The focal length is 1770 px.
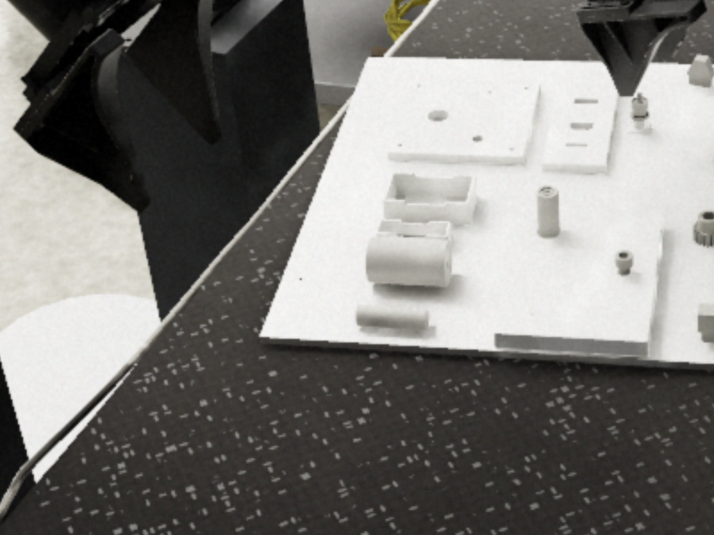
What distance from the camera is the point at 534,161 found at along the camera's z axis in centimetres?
139.1

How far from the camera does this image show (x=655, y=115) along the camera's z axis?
4.681ft

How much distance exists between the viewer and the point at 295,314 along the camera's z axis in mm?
1267

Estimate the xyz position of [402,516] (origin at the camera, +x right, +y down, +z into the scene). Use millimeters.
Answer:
(28, 155, 1106)

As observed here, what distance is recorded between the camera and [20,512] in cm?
114.3

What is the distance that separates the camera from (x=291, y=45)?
1.70 metres

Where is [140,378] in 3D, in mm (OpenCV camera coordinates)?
(-152, 78, 1238)

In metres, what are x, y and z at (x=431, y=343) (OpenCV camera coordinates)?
(0.051, 0.053, 1.227)

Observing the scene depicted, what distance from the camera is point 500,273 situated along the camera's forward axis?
1281mm

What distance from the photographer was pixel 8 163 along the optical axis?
2953mm

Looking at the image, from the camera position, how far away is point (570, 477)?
44.09 inches

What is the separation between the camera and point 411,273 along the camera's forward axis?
1.26 meters

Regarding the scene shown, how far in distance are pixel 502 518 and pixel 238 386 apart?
225mm
